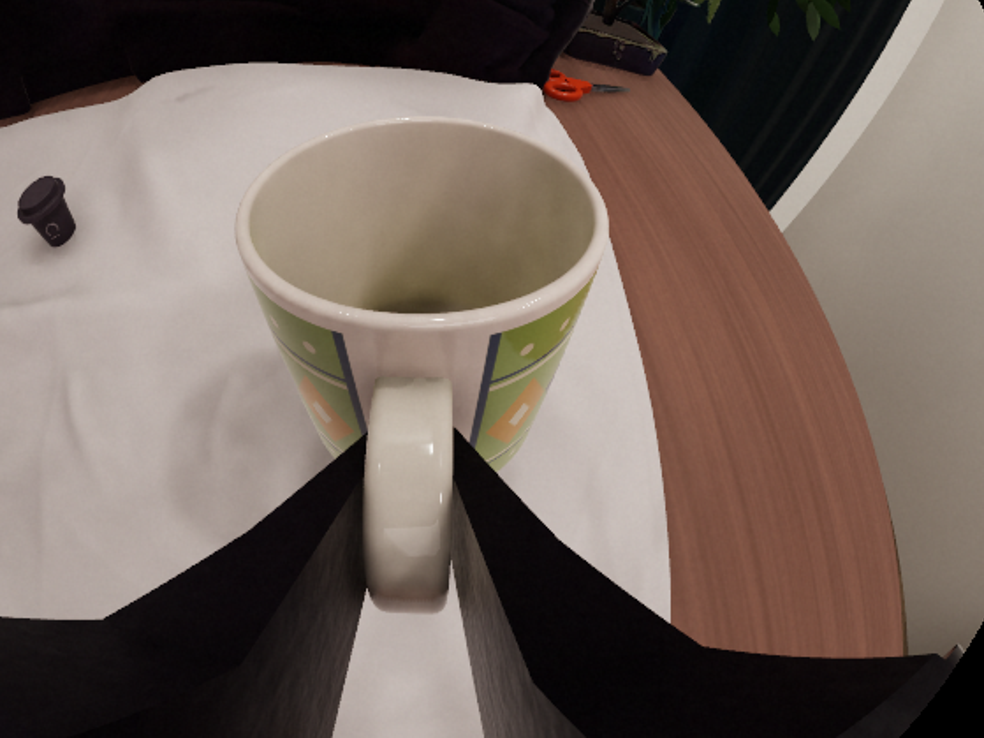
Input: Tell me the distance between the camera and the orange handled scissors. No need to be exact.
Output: 14 in.
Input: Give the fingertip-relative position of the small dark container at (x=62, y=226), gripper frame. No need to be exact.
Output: Left: 9 in / up: 2 in / forward: 5 in.
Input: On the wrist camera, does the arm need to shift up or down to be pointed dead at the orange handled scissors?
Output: Up.
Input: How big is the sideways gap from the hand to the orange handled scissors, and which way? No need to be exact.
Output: Right: 5 in.
